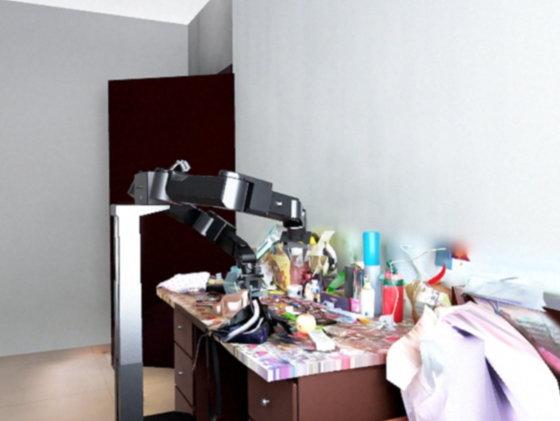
the black shoulder bag at (x=260, y=313)/the white polka dot cloth at (x=183, y=286) farther from lens:
The white polka dot cloth
the point at (x=174, y=181) distance from viewpoint:
168 centimeters
depth at the point at (x=338, y=408):
145 centimeters
the point at (x=278, y=386) depth value:
148 centimeters
camera range gap the point at (x=174, y=270) over the point at (x=126, y=395):
176 centimeters
range to the point at (x=262, y=390):
159 centimeters
the point at (x=162, y=140) distance to camera:
362 centimeters
